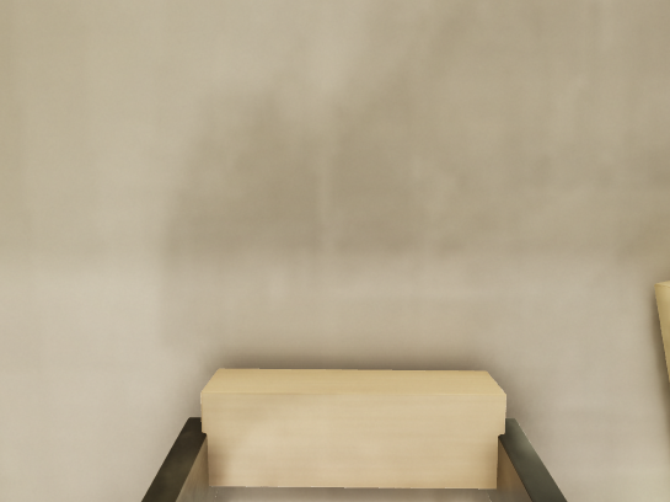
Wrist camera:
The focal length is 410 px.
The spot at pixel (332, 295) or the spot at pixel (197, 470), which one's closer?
The spot at pixel (197, 470)
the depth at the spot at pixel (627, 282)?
117 millimeters
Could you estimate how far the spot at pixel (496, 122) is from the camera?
114 millimeters
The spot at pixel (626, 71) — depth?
112 millimeters
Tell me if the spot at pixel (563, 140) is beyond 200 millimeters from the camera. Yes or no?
No
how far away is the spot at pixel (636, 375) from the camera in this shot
119 millimeters
